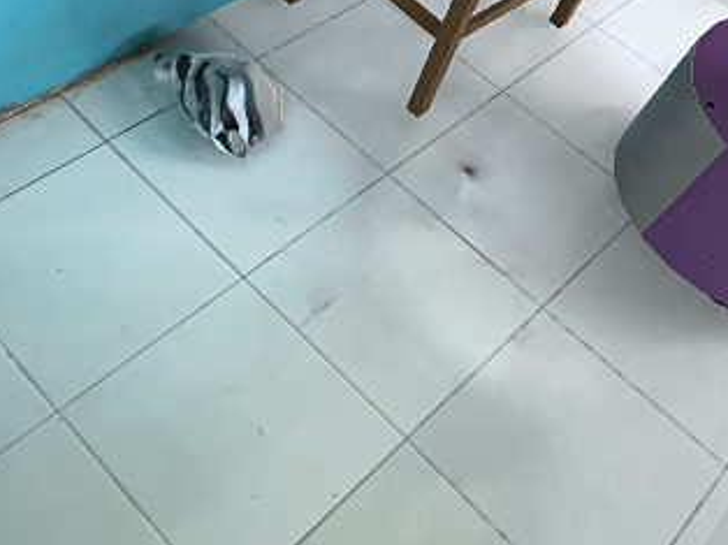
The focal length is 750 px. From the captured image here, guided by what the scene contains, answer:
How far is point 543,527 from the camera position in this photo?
1.249 metres

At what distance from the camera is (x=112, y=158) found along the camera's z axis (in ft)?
4.632

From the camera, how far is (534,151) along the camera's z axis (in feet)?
5.624

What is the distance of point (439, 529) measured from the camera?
47.17 inches

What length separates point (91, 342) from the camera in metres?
1.201

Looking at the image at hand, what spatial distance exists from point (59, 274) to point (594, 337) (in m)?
0.985

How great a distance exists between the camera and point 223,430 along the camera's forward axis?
1185 mm

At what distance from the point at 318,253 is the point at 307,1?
0.723 m

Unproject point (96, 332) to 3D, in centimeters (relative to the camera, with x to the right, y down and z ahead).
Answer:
(-45.4, 10.1, 121.2)

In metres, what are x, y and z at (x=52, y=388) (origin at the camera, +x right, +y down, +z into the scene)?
(-0.502, 0.185, 1.141)

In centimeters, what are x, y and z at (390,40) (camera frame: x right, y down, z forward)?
(4.8, -54.0, 179.9)

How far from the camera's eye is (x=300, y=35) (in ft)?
5.683

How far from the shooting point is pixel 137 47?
5.192ft

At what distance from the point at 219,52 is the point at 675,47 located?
116.2cm

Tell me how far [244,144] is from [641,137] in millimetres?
768

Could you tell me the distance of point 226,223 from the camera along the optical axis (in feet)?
4.595
